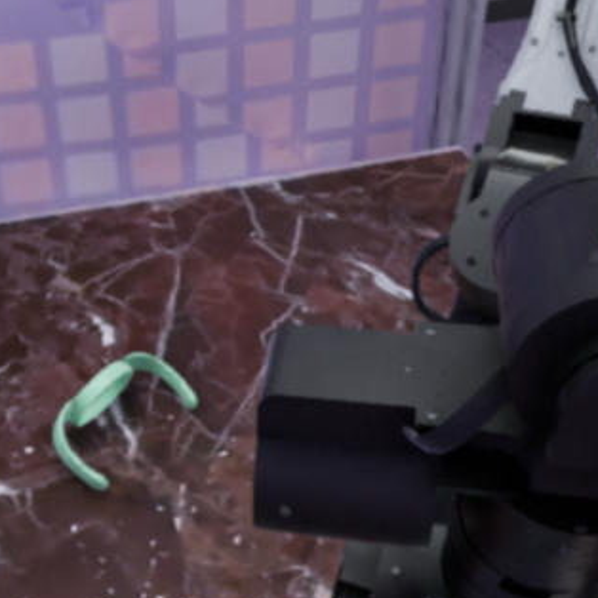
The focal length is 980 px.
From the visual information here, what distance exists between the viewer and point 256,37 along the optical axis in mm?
1101

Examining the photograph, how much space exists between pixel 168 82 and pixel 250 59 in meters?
0.097

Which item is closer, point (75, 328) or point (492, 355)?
point (492, 355)

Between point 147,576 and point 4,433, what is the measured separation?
0.631 ft

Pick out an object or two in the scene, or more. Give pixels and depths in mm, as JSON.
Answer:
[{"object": "green bottle handle", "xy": [113, 374], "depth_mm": 772}]

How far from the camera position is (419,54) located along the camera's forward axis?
1185 mm

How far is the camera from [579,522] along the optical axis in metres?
0.312

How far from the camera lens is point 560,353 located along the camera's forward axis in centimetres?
27.0

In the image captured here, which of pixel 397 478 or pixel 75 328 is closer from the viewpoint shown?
pixel 397 478

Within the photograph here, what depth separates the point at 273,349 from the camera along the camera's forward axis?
1.087 feet

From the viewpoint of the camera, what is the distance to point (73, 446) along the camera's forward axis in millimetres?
790

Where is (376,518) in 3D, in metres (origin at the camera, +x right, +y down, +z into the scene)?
(0.024, 0.071, 0.325)

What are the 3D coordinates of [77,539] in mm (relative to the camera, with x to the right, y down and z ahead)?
(-164, 179, 715)

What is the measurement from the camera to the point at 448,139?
1.202 meters

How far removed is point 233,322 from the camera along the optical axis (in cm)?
92.4

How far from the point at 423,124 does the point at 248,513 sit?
655mm

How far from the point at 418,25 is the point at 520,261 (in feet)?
3.031
